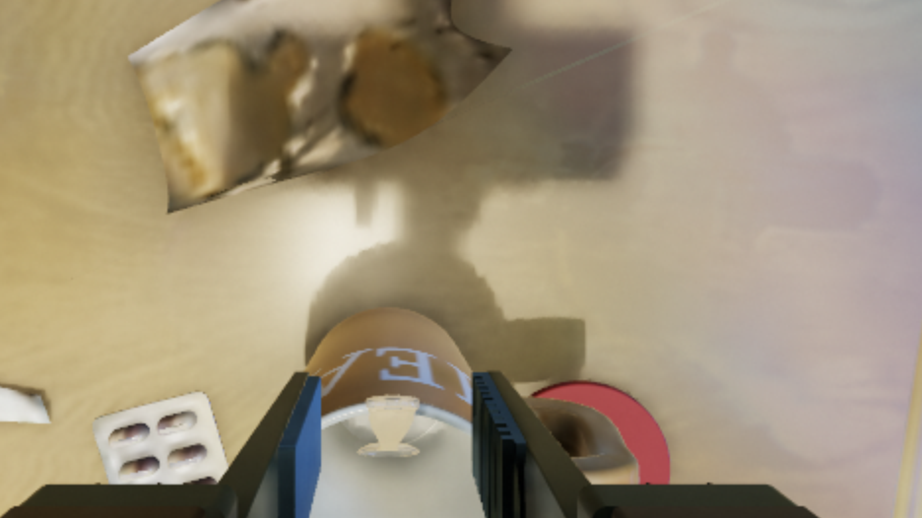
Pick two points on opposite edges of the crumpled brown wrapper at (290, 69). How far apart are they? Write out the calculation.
Actual size ~ 13.8 cm
Endpoints: (149, 110), (454, 23)
Size in the image = sqrt((454 - 149)**2 + (110 - 23)**2) = 317 px
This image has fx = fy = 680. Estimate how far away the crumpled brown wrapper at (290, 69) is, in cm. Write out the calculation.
Distance from the camera = focal length * actual size / size in the image = 680 * 13.8 / 317 = 29.6 cm
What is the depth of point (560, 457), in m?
0.112
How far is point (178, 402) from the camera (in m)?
0.327
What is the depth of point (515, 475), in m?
0.119
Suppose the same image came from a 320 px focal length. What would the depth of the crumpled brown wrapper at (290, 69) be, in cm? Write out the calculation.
Distance from the camera = focal length * actual size / size in the image = 320 * 13.8 / 317 = 13.9 cm
